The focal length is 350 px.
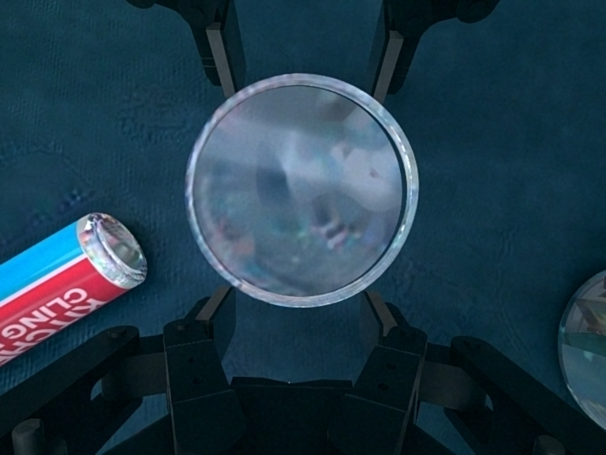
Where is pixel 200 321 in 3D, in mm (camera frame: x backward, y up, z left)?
(-118, -32, 35)

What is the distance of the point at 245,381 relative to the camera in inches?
3.56

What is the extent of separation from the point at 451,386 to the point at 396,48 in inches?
4.59

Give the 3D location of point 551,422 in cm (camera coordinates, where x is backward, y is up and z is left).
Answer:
(-7.6, -4.2, -5.4)

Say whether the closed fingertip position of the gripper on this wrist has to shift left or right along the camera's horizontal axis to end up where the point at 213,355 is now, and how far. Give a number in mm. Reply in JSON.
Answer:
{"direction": "left", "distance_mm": 20}

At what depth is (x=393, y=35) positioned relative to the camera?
0.414ft

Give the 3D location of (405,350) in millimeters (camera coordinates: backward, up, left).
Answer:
(-104, -36, -30)

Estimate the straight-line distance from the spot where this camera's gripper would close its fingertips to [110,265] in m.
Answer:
0.09

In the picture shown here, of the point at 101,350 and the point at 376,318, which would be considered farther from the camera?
the point at 376,318

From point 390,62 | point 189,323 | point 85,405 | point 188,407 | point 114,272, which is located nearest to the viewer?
point 188,407

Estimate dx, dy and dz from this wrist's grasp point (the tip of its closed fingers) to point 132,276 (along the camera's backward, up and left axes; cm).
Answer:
(-2.3, 1.3, 8.5)

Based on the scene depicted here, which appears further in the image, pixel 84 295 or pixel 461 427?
pixel 84 295

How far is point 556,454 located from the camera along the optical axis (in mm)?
68

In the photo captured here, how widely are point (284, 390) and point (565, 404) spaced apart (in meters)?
0.07

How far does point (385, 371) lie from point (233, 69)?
125mm

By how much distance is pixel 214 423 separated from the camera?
0.206 ft

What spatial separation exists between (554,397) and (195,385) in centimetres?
8.4

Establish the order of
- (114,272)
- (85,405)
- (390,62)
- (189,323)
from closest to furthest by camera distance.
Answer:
(85,405) < (189,323) < (390,62) < (114,272)

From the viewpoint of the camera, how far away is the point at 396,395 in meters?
0.08

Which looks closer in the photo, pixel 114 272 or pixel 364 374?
pixel 364 374

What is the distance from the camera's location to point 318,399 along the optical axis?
0.08 m

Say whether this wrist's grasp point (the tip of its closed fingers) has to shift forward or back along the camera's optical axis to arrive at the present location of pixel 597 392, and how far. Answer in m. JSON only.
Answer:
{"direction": "forward", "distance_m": 0.020}

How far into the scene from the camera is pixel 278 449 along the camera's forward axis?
0.07 meters

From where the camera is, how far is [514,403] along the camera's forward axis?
83 millimetres

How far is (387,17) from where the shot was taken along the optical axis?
0.13 m

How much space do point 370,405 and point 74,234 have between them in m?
0.16

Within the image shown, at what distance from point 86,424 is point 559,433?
0.11m
